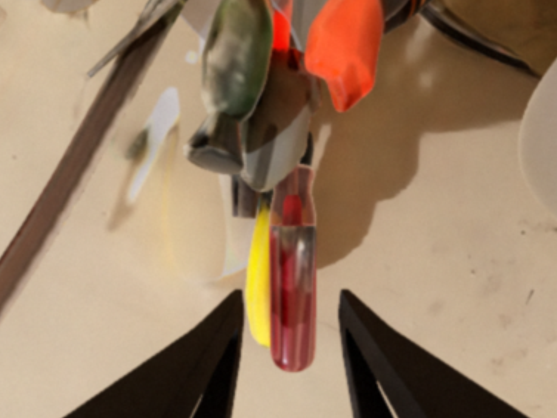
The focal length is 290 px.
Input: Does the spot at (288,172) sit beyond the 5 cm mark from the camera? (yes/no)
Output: Yes.
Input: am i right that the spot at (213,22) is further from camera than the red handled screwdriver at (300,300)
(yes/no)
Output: No.
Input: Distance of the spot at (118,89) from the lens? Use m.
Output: Estimated at 0.09 m.
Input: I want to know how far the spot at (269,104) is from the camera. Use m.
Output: Its depth is about 0.10 m.
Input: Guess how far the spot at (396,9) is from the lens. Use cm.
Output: Around 11 cm.
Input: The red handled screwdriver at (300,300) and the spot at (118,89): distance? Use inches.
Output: Approximately 4 in.
